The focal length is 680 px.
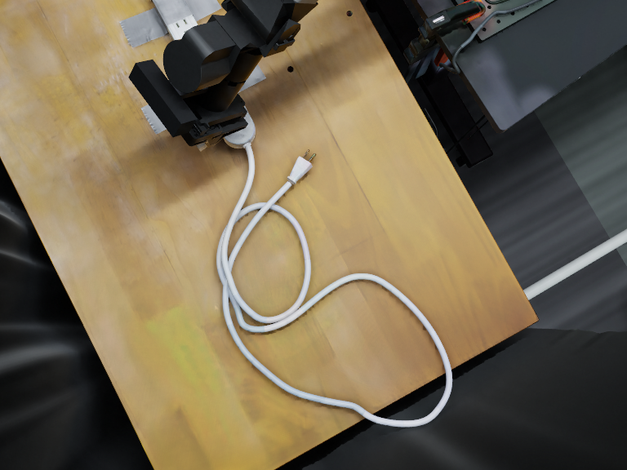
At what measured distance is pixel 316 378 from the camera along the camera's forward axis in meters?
0.99

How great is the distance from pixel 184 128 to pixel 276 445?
0.48 m

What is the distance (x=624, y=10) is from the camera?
101.8 cm

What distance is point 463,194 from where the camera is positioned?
104.0 centimetres

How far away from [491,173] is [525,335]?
2.647 feet

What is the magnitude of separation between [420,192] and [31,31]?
2.099 ft

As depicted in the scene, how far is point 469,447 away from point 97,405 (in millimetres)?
621

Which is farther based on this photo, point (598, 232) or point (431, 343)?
point (598, 232)

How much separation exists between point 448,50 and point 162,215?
486 millimetres

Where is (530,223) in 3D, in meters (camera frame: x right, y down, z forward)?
(0.581, -0.032, 1.817)

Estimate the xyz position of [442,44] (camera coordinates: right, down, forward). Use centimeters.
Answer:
(19.1, -28.1, 99.9)

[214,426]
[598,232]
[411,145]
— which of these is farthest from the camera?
[598,232]

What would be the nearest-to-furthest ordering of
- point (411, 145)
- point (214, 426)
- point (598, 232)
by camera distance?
1. point (214, 426)
2. point (411, 145)
3. point (598, 232)

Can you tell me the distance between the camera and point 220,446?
96.5cm

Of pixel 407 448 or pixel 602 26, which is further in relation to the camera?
pixel 602 26

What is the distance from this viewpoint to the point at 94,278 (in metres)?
0.99

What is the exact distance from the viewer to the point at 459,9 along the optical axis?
964mm

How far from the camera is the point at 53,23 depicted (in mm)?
1035

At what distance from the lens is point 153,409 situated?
3.171 ft

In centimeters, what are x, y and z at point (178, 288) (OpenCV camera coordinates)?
(-19.8, 7.8, 99.2)

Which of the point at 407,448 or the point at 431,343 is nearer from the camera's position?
the point at 407,448

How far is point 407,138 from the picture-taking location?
1046 mm

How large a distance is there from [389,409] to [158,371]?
429mm
